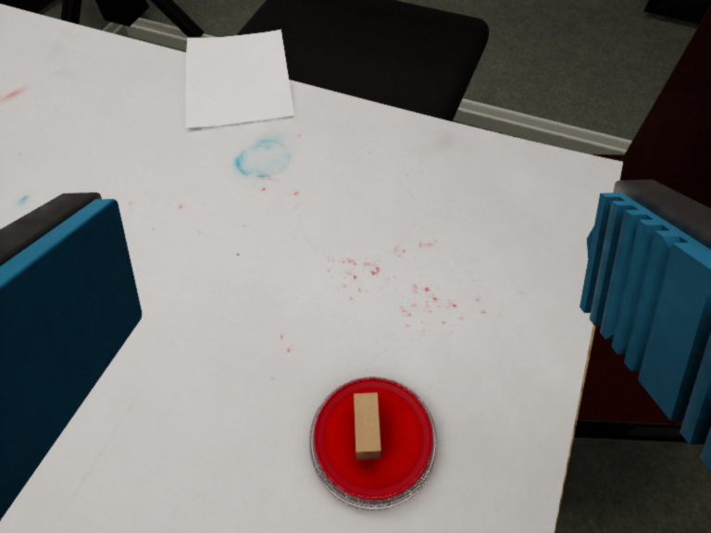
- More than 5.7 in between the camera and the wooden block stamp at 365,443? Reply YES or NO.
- YES
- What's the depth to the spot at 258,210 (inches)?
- 18 in
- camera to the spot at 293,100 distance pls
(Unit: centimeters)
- 52 cm
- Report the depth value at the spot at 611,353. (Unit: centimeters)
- 80 cm
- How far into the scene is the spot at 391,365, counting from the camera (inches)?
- 15 in
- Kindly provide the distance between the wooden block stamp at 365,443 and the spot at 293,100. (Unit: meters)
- 0.35 m
